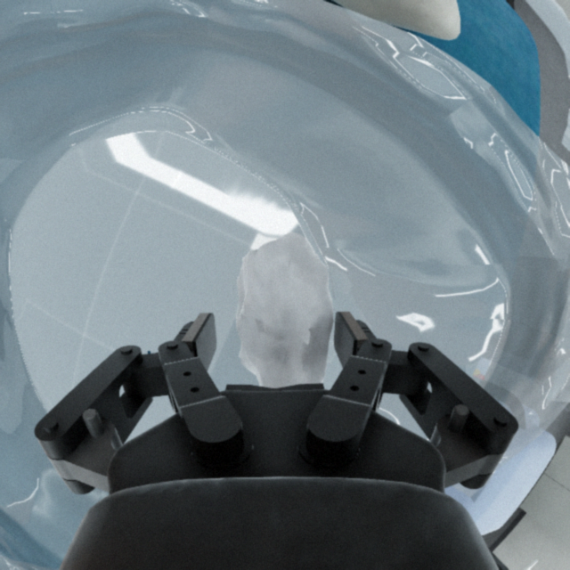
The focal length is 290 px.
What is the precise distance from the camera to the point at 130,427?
0.087 meters

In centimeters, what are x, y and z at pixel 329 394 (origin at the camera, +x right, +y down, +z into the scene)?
(1.2, 2.9, 7.2)

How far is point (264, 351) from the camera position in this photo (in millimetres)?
130

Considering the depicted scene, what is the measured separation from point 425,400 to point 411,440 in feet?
0.159

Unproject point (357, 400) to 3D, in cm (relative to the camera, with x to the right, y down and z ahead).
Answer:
(1.9, 3.0, 6.9)

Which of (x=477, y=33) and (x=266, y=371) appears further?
(x=477, y=33)

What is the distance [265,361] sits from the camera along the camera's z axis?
131 millimetres

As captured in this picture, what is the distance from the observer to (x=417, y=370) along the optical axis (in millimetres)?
101

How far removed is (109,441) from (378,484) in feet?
0.243

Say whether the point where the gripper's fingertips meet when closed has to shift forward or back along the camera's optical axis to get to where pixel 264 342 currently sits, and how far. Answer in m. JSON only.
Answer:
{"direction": "back", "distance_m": 0.024}

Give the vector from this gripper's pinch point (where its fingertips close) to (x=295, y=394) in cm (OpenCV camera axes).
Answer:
(0.8, 0.9, -7.2)

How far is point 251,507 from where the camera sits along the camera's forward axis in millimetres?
22

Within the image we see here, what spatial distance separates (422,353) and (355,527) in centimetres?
9.3

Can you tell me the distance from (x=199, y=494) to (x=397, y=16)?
22.3cm

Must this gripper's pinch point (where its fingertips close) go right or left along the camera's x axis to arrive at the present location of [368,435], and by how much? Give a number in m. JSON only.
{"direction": "right", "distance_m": 0.026}

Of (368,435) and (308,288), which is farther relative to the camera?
(308,288)

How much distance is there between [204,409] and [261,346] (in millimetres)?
68

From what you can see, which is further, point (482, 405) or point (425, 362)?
point (425, 362)

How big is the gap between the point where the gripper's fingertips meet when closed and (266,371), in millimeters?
28

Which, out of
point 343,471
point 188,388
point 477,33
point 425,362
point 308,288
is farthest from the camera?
point 477,33

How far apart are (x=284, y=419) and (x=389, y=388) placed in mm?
56

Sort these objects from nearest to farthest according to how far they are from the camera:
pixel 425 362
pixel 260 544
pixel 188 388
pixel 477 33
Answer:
pixel 260 544
pixel 188 388
pixel 425 362
pixel 477 33

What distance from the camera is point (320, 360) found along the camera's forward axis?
14.2cm

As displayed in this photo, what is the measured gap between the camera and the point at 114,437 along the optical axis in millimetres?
66

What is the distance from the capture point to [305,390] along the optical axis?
0.084 meters

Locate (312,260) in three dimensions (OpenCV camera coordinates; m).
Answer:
(0.013, -0.012, 0.137)

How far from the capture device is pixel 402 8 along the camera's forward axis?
0.104 metres
